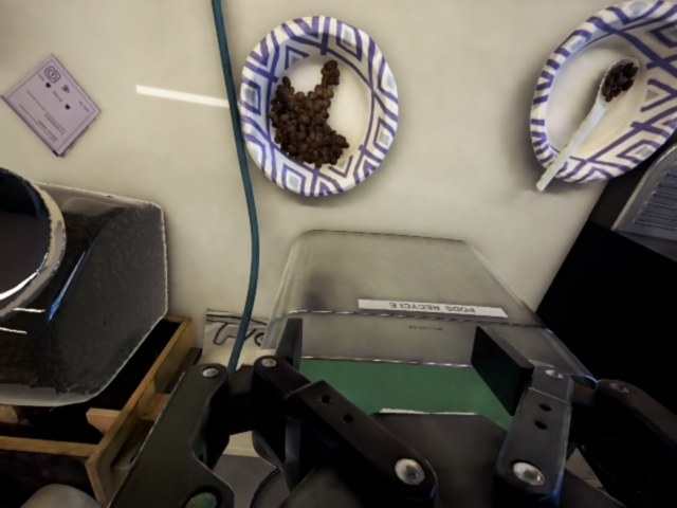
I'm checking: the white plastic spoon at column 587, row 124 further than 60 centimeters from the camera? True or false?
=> False
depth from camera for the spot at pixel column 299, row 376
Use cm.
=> 10.1
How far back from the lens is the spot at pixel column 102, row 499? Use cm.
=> 28.9
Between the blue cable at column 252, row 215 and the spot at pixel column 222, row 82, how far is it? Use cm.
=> 13.6
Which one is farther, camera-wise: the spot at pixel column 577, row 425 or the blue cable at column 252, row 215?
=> blue cable at column 252, row 215
